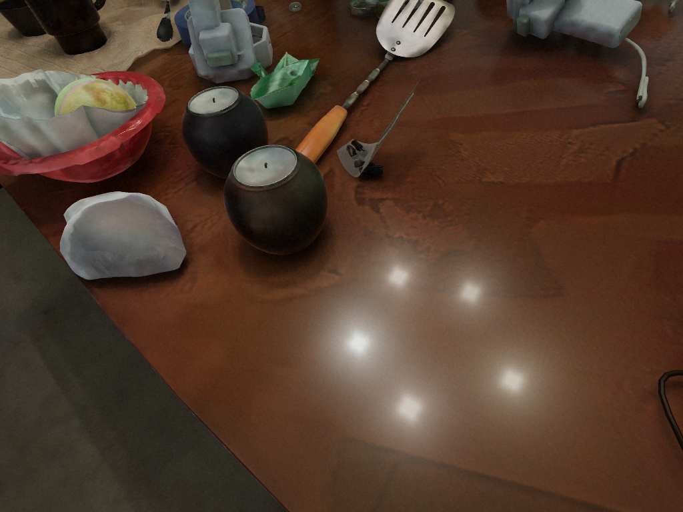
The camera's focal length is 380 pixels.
The crumpled white tissue at pixel <114, 246> is at a depth of 24.5 centimetres.
A string stretched from the point at <84, 335> to the red bowl at pixel <132, 145> would measure 109.6 centimetres.
The distance from the camera to the tea light at pixel <264, 173> comes out to 23.0 centimetres.
Relative to the camera, the orange handled slotted spatula at pixel <331, 123> sits at a depth of 33.3 centimetres.
The scene depth at the red bowl at pixel <132, 145> is 32.3 centimetres.
